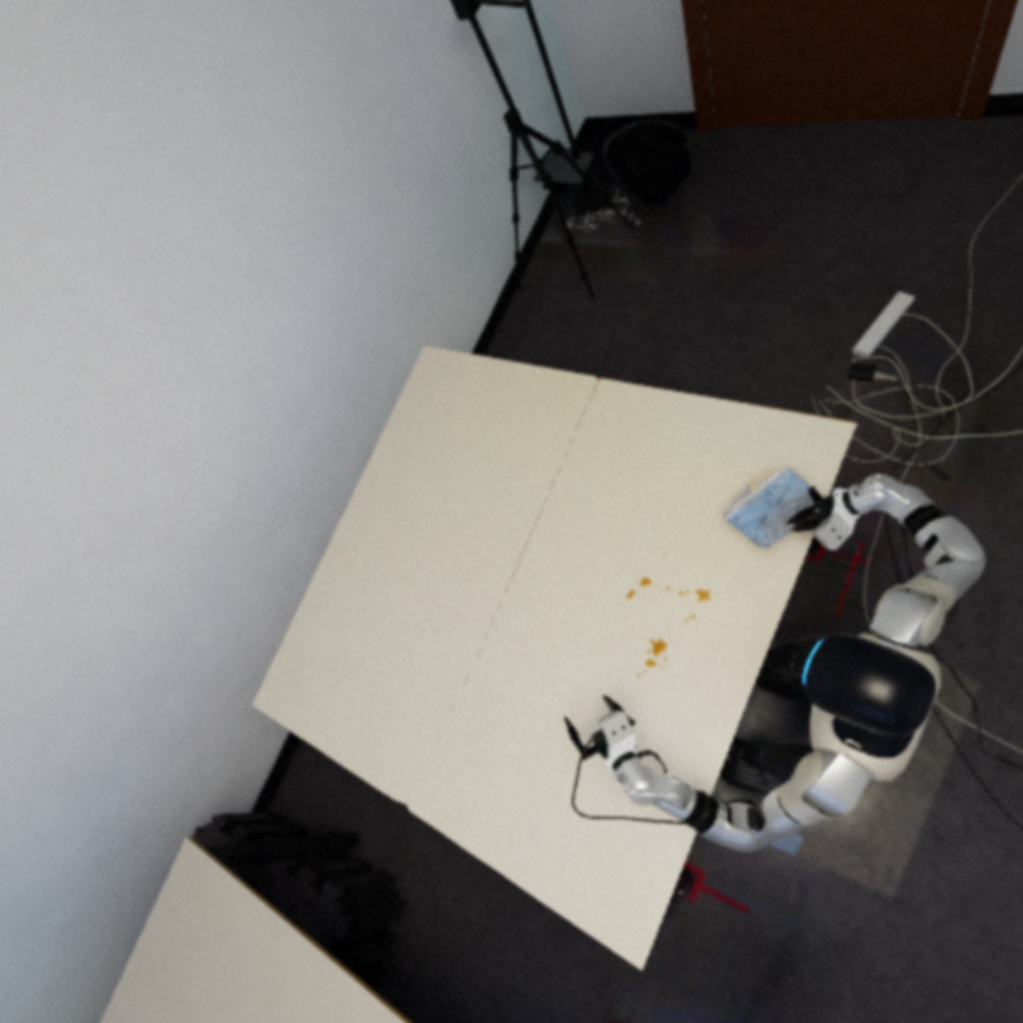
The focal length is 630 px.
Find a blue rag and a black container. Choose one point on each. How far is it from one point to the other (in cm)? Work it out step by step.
Blue rag: pixel (776, 498), depth ≈ 135.7 cm
Black container: pixel (652, 192), depth ≈ 265.2 cm
Difference in the image plane ≈ 140.3 cm
Depth difference = 265.2 − 135.7 = 129.5 cm
Distance = √(difference in the image plane² + depth difference²) = √(140.3² + 129.5²) = 190.9 cm
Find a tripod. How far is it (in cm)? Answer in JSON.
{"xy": [466, 8], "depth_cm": 181.5}
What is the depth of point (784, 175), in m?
2.496
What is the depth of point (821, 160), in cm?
244.7
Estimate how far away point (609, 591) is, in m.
1.474
